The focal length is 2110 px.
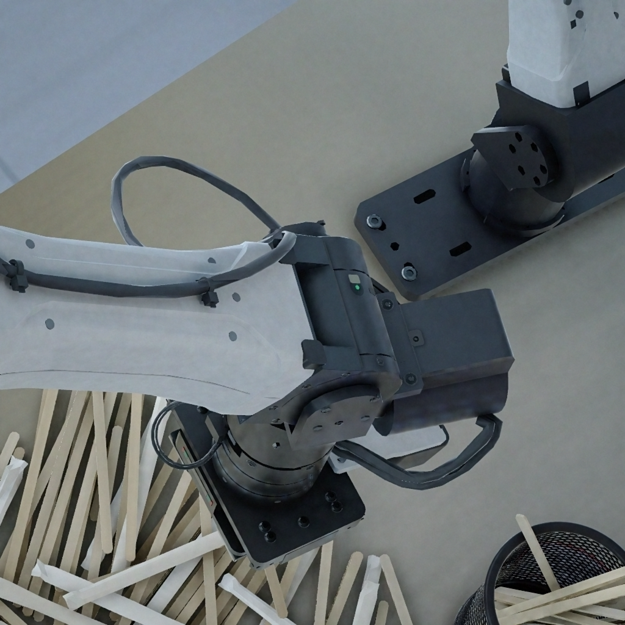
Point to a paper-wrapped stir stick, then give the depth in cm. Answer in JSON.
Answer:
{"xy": [111, 582], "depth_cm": 114.6}

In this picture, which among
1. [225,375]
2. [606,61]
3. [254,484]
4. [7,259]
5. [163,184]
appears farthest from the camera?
[163,184]

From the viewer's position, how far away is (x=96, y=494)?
1.18m

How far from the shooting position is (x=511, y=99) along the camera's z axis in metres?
1.18

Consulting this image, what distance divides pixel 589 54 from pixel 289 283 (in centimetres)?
32.5

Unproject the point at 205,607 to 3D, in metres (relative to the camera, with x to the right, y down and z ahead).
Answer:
(-0.059, 0.162, 1.160)

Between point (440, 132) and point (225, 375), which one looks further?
point (440, 132)

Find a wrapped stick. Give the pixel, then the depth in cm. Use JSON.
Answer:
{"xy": [241, 591], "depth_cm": 116.9}

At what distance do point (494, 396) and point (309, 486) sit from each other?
0.12m

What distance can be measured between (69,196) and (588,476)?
1.150 feet

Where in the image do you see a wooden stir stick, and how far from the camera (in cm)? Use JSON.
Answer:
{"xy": [209, 558], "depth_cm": 117.1}

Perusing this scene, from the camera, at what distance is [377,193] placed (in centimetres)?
129.8

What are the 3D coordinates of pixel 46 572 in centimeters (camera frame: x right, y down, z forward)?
(-14.4, 14.1, 114.3)

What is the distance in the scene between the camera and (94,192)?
1.26 m

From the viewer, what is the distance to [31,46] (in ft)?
7.07

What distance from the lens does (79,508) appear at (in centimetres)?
117.2

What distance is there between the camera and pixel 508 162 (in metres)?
1.20

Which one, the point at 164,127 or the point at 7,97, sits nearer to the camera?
the point at 164,127

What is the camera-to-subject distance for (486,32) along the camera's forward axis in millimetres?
1362

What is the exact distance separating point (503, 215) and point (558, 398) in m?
0.12
